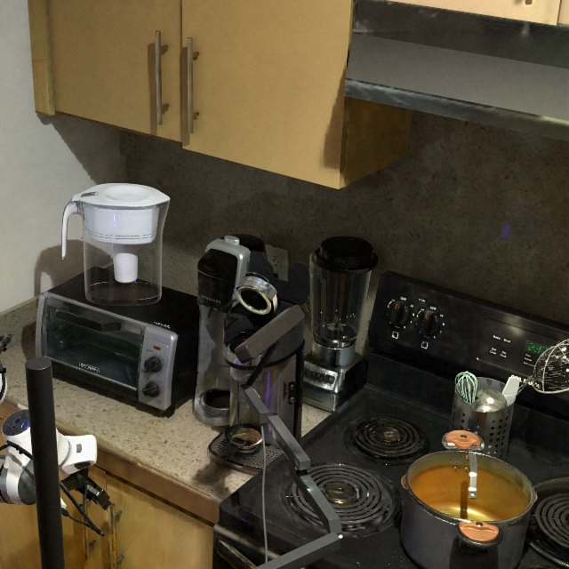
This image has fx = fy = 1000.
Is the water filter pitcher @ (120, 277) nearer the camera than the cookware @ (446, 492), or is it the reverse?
the cookware
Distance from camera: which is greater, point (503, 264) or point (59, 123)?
point (59, 123)
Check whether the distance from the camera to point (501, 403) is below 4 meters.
yes
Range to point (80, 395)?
2.4 meters
